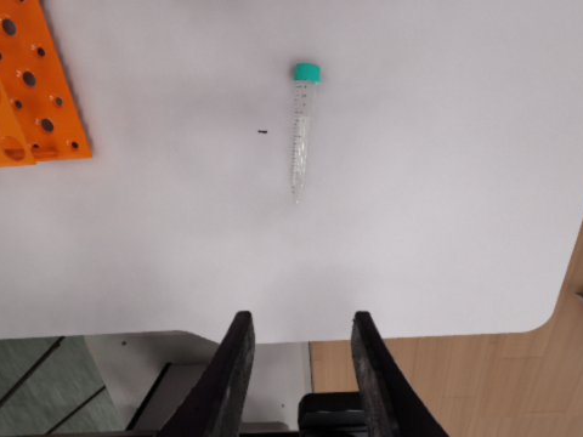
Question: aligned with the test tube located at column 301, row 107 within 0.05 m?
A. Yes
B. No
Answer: B. No

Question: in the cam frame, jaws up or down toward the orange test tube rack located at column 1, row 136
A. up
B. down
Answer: A. up

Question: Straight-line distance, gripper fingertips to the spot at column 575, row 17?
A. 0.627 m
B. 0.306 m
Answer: B. 0.306 m

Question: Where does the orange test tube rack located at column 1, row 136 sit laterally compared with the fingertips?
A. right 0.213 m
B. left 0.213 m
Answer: B. left 0.213 m

